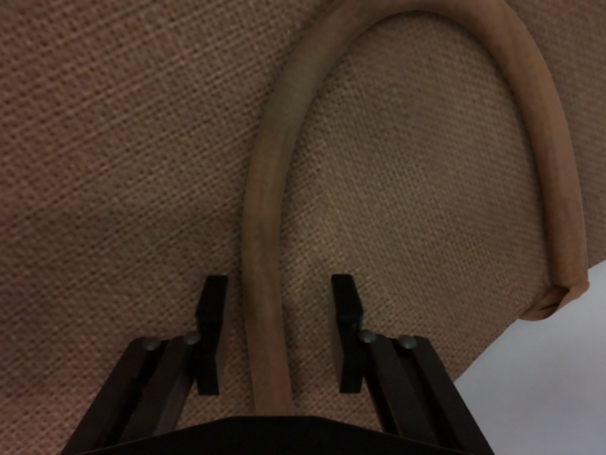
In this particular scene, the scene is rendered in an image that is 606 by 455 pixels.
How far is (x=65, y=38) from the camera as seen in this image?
98 millimetres

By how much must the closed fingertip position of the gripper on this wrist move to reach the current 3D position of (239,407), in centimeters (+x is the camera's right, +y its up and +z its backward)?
(-1.6, -4.3, -1.7)

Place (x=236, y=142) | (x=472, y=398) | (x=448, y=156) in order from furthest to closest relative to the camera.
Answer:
(x=472, y=398) > (x=448, y=156) > (x=236, y=142)

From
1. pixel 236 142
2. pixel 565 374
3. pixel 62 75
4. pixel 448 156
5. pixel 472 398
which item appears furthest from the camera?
pixel 565 374

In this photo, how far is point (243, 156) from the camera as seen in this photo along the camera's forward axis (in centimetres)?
12.9

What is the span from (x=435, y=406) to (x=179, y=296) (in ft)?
0.279

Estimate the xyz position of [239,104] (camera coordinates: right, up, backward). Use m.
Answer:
(-0.021, 0.041, -0.125)

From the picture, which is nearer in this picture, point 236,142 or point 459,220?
point 236,142

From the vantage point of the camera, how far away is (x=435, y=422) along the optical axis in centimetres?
9.1

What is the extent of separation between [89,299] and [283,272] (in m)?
0.066

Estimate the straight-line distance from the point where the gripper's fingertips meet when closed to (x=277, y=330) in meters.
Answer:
0.013

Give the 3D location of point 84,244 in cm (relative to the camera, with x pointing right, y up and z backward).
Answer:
(-6.8, -0.5, -11.3)

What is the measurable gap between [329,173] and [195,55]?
0.202ft

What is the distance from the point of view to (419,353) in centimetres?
9.6

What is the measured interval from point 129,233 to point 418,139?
0.113 meters

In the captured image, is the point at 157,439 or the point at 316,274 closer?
the point at 157,439

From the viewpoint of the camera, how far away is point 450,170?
15.9 cm

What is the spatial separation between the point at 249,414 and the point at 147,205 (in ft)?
0.278

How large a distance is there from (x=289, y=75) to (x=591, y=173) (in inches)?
5.73

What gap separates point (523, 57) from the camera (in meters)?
0.139

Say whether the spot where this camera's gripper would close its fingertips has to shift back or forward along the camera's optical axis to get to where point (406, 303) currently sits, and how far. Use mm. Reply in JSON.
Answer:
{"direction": "forward", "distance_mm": 38}

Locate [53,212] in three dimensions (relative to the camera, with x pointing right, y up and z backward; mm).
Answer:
(-74, 5, -107)

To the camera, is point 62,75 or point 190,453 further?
point 62,75

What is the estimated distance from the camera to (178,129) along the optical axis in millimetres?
118

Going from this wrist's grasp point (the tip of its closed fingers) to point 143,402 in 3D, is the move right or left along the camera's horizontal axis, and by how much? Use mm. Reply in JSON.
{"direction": "left", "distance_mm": 27}

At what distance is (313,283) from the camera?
0.479 ft

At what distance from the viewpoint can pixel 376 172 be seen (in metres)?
0.149
